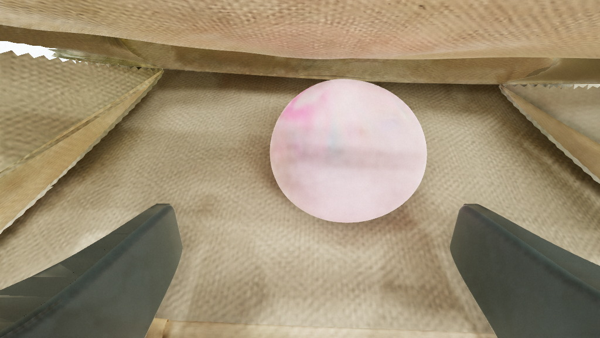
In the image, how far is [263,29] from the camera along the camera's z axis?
10.7 centimetres

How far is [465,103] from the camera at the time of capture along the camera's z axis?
20.3 cm

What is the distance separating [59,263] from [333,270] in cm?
8.7

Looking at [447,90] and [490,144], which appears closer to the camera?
[490,144]

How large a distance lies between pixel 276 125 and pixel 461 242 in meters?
0.08

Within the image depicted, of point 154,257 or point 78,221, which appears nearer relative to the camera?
point 154,257

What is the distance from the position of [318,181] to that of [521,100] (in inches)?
5.36

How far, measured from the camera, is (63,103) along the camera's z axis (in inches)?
5.11

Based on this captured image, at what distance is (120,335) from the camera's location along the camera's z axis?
7.7cm

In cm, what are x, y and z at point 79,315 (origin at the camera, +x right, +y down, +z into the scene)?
(-4.5, 3.0, 6.3)

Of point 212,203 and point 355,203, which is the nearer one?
point 355,203

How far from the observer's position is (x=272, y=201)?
145 mm

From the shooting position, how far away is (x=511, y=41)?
0.11m

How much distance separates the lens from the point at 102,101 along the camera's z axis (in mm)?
147

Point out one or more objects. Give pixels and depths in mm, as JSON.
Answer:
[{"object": "pink ball", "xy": [359, 141], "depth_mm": 107}]

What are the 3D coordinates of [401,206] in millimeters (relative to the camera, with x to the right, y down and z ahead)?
(47, 17, 142)

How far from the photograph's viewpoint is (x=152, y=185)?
154 mm

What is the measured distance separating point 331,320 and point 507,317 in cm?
5.3
